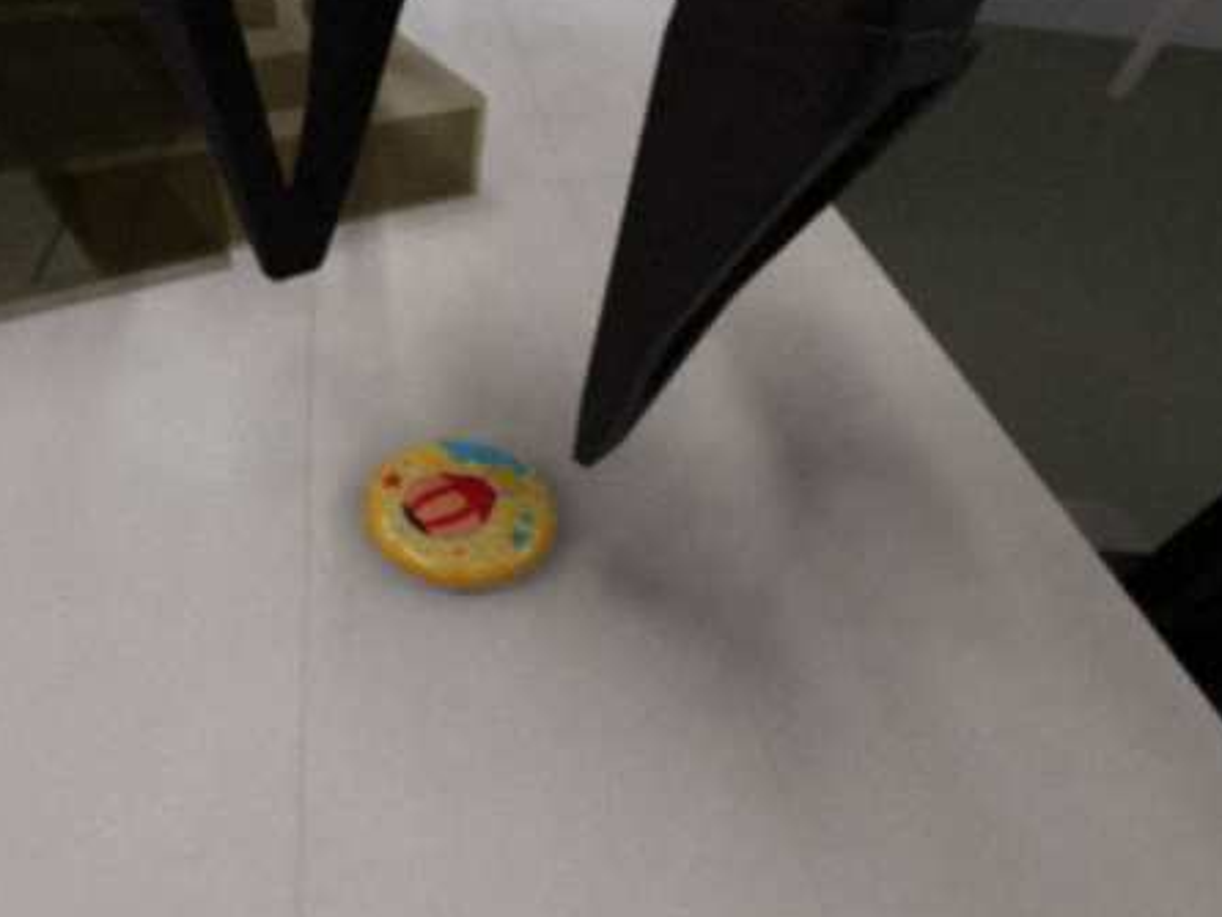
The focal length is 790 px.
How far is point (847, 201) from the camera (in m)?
1.640
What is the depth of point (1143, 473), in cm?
119.1
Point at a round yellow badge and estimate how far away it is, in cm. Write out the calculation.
Location: (440, 503)
Opposite edges: (363, 513), (554, 513)
Apparent span = 554 − 363 = 191 px
Physical span ≈ 4.3 cm
Depth = focal length × physical span / apparent span = 790 × 4.3 / 191 = 17.8 cm
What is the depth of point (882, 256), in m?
1.511
